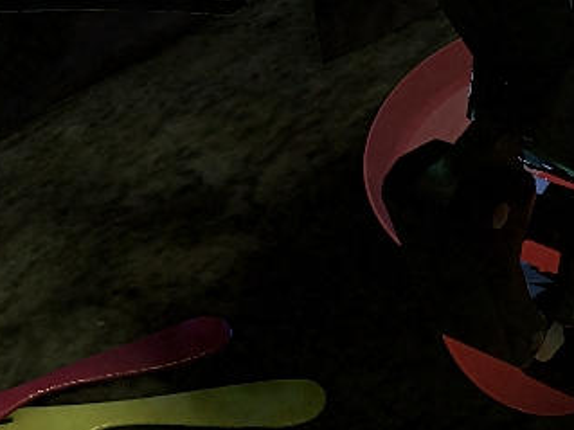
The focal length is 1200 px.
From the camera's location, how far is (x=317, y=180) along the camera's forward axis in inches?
22.90

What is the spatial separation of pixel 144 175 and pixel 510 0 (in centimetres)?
38.8

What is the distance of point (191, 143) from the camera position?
2.046ft

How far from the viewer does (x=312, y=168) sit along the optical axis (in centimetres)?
58.9

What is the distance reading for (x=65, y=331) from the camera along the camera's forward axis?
21.72 inches

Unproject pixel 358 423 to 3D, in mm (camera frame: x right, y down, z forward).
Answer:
(29, 84, 478)

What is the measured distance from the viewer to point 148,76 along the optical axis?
672 millimetres

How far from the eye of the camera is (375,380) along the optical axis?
0.49 meters

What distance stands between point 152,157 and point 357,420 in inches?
8.14

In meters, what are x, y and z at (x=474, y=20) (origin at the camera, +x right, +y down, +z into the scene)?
(0.040, -0.042, 0.257)

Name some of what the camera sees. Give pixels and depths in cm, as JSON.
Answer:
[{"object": "pink utensil", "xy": [186, 337], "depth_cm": 52.4}, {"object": "yellow-green utensil", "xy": [213, 405], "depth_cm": 49.5}]

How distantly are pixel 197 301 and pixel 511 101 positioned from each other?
0.30m

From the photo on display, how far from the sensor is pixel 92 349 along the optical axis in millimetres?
540

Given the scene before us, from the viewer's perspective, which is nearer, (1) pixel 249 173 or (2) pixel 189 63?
(1) pixel 249 173

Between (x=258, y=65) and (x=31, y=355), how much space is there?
0.677ft

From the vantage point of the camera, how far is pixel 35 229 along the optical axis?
0.61 meters
